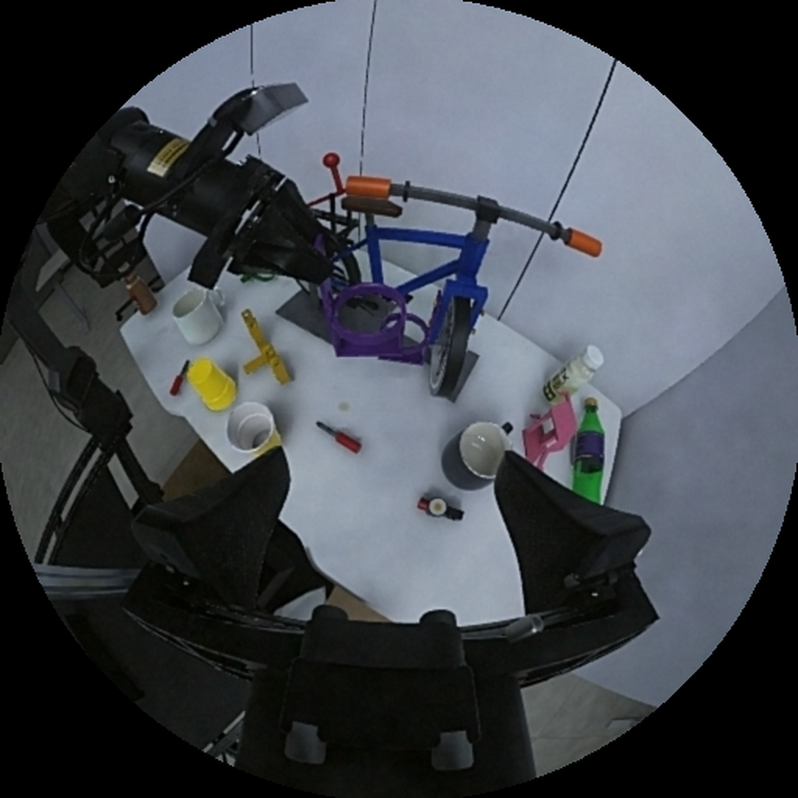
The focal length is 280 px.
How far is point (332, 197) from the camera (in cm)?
30.3
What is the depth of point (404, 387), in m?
0.480
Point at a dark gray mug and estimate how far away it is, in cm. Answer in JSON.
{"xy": [463, 471], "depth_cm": 34.5}
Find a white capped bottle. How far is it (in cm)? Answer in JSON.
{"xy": [580, 368], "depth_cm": 39.8}
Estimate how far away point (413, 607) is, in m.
0.319
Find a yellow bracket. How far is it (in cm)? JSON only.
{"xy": [257, 338], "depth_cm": 45.7}
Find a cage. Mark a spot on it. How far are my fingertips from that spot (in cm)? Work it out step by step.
Where the fingertips would meet: at (392, 469), depth ≈ 11.9 cm
Cage: at (353, 346), depth ≈ 31.0 cm
Forward = object depth - fingertip depth = 31.0 - 11.9 = 19.1 cm
Right of the fingertips ≈ -5.0 cm
Down from the fingertips ≈ -9.0 cm
Distance = √(forward² + right² + down²) = √(19.1² + (-5.0)² + (-9.0)²) = 21.7 cm
